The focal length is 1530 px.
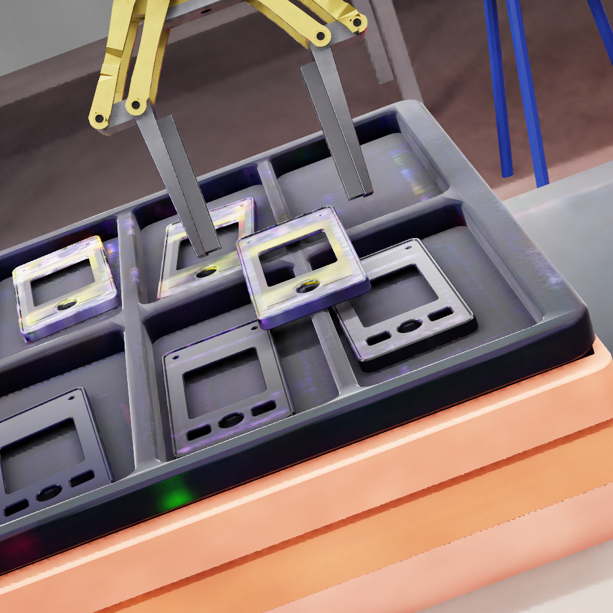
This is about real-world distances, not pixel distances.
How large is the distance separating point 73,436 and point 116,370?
5.5 cm

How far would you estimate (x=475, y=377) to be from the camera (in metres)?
0.580

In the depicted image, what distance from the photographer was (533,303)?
1.987ft

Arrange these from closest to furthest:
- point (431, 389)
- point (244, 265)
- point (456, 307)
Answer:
point (431, 389)
point (456, 307)
point (244, 265)

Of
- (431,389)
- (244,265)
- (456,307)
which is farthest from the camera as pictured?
(244,265)

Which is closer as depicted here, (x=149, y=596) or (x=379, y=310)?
(x=149, y=596)

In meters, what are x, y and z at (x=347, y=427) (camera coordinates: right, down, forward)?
(0.015, 0.046, 0.580)

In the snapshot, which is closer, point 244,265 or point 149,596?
point 149,596

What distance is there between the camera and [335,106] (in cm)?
72.7

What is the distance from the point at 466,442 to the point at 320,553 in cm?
7.3

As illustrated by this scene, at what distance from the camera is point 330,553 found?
597 mm

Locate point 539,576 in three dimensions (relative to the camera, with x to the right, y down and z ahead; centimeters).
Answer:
(9.2, 10.6, 60.2)

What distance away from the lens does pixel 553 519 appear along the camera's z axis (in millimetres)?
606

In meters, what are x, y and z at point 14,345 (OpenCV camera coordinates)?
(-0.150, 0.020, 0.783)

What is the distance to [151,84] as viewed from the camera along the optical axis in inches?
28.52

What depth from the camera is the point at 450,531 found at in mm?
601

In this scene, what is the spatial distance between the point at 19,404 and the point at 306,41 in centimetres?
22.1

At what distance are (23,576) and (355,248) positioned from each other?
23.4cm

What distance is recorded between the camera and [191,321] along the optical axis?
72.9 cm

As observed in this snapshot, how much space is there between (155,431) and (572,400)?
167mm

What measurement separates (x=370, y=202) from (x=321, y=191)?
0.151ft

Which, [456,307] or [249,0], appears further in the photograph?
[249,0]

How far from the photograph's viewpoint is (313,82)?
72.8cm
